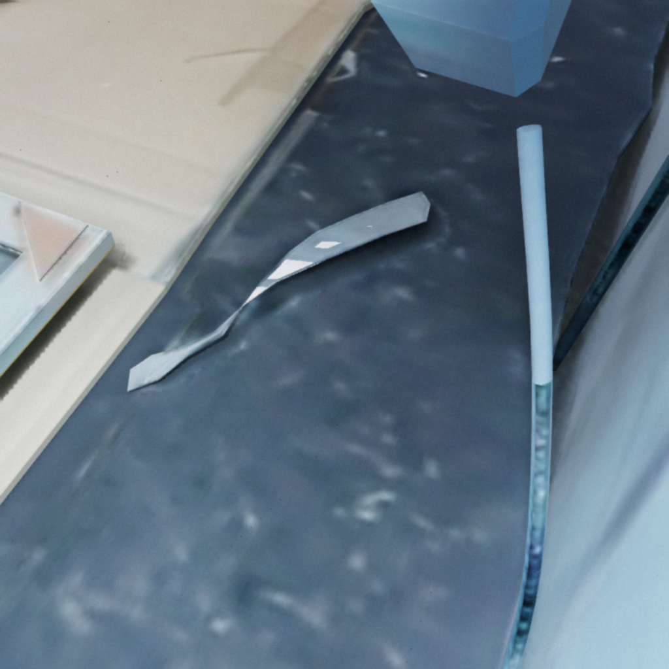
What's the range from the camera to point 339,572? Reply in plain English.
It's about 0.194 metres away.

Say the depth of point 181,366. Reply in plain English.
About 0.233 metres.

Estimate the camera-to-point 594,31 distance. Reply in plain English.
Point 594,31 sits about 0.372 metres away.

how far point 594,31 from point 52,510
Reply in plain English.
About 0.362 metres apart.

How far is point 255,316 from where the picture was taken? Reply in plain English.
It's about 0.247 metres away.

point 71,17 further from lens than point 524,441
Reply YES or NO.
YES

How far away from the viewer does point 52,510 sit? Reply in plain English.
Maybe 0.201 metres.

